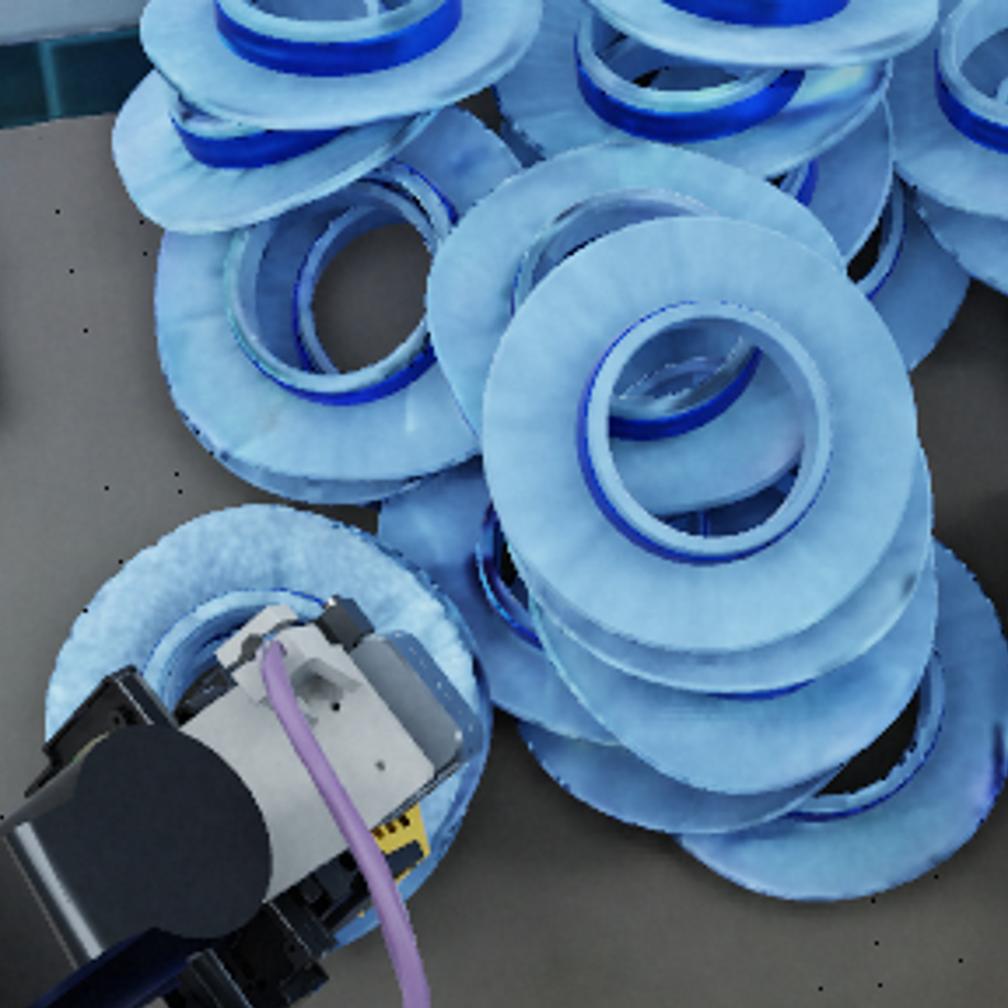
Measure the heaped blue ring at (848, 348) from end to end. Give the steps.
True size ≈ 13.4 cm
Opposite edges: (544, 280), (855, 591)
Size in the image = √((855 − 544)² + (591 − 280)²) = 440 px
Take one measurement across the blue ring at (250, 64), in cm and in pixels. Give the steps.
True size ≈ 11.5 cm
Opposite edges: (154, 64), (513, 64)
Size in the image = 513 − 154 = 359 px
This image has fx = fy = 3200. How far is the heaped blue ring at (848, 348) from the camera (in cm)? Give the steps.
Distance from the camera = focal length × true size ÷ size in the image = 3200 × 13.4 ÷ 440 = 97.5 cm
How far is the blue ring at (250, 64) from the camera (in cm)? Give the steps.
Distance from the camera = focal length × true size ÷ size in the image = 3200 × 11.5 ÷ 359 = 102.5 cm
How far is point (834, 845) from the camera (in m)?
1.064
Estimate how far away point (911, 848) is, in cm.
106.4
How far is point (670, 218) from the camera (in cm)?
97.6
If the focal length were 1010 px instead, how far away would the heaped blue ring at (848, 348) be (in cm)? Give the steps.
Distance from the camera = focal length × true size ÷ size in the image = 1010 × 13.4 ÷ 440 = 30.8 cm
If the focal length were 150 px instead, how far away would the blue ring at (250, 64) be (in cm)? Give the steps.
Distance from the camera = focal length × true size ÷ size in the image = 150 × 11.5 ÷ 359 = 4.8 cm
